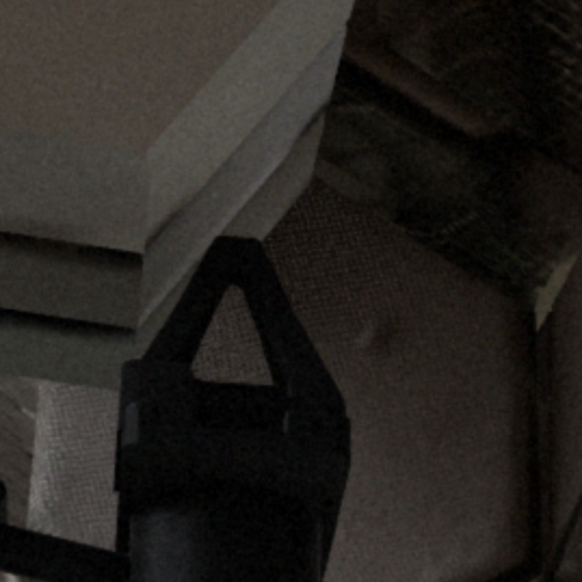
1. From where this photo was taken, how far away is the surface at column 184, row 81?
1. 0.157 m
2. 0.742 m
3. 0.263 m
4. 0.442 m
2. 0.742 m
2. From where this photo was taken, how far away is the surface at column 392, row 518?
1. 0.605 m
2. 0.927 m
2. 0.927 m
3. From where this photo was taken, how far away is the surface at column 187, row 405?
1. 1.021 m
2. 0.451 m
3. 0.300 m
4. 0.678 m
4. 0.678 m
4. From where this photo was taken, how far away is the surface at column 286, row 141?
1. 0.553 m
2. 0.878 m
2. 0.878 m
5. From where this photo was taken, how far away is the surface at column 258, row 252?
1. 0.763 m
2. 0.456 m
1. 0.763 m
